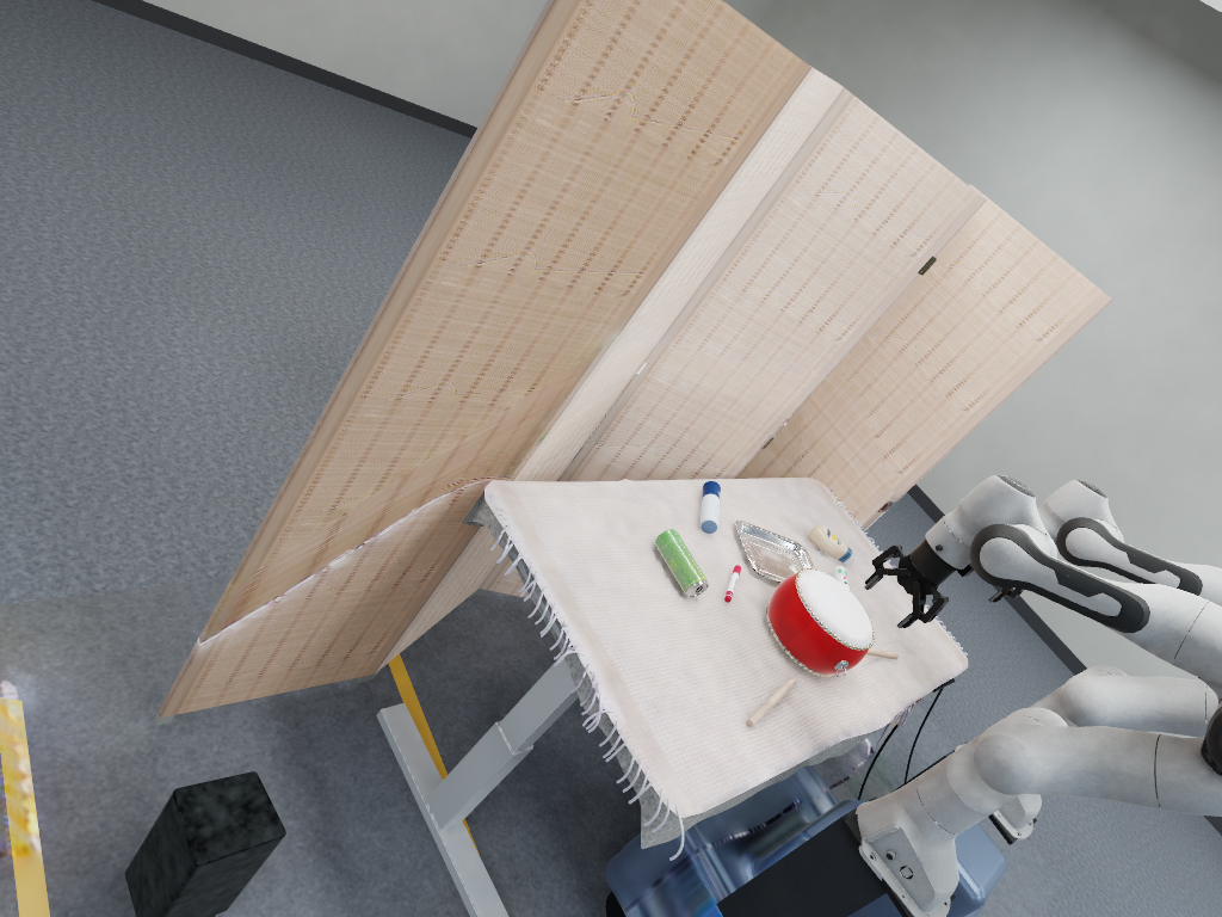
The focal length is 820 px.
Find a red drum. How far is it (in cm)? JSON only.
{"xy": [829, 631], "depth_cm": 174.0}
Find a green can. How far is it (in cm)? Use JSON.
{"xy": [678, 555], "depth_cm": 175.7}
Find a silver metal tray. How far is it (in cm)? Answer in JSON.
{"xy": [770, 557], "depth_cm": 208.8}
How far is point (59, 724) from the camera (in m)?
1.586
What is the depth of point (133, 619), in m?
1.818
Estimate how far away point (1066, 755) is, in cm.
128.2
